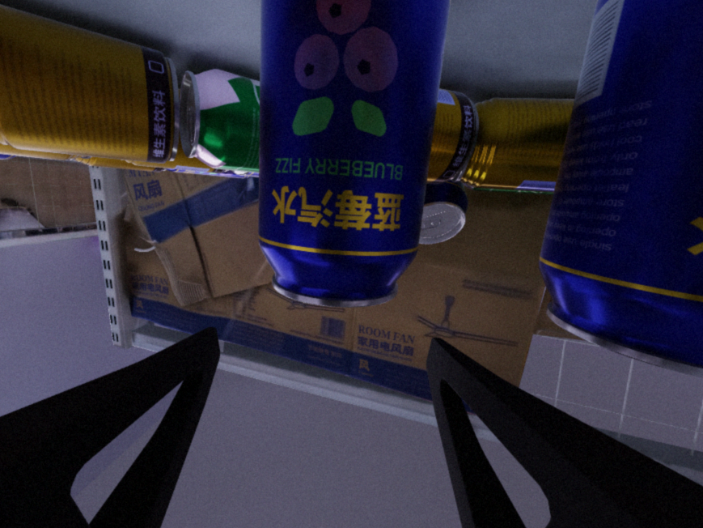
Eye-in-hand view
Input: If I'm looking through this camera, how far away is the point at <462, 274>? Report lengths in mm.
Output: 349 mm.
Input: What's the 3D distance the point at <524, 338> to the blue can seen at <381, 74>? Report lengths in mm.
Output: 340 mm.
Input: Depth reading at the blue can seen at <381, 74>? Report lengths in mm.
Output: 83 mm.
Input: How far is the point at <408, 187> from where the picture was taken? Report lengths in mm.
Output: 97 mm.
